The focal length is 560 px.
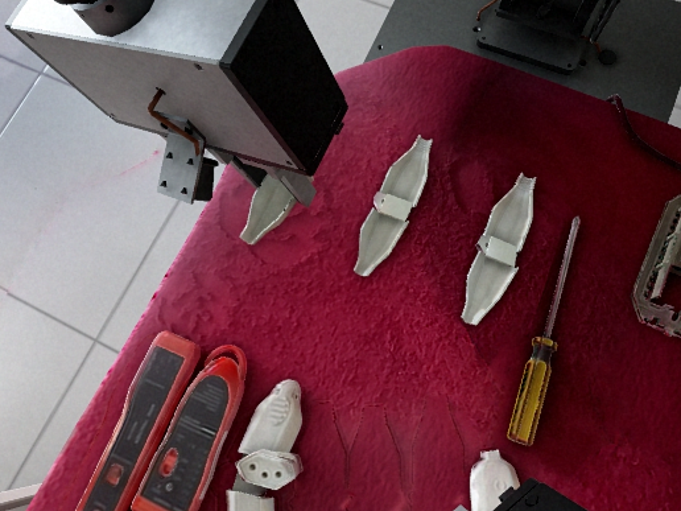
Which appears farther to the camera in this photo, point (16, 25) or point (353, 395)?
point (353, 395)

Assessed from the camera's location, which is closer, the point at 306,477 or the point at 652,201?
the point at 306,477

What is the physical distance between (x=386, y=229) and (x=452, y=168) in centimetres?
7.7

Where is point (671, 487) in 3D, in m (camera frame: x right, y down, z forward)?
(0.227, 0.160, 0.390)

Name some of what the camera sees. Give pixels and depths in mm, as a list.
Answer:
- orange cable tester (170, 478): 383 mm
- white plug housing (280, 200): 394 mm
- yellow handled screwdriver (527, 396): 397 mm

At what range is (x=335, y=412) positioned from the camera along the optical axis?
416mm

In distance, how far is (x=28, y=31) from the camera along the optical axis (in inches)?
10.43

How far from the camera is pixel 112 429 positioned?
42.2cm

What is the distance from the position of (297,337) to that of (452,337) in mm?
119

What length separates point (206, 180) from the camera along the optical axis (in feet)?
1.017

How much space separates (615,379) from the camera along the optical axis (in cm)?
41.2

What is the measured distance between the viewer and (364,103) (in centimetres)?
48.9

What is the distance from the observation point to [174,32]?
225mm

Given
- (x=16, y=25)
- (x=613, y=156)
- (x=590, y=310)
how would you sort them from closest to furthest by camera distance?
(x=16, y=25) < (x=590, y=310) < (x=613, y=156)

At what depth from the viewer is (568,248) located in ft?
1.411

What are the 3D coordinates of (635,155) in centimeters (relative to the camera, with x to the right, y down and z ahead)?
(23.9, -8.1, 46.0)

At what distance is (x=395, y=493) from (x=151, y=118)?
0.983ft

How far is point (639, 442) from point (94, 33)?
1.390 ft
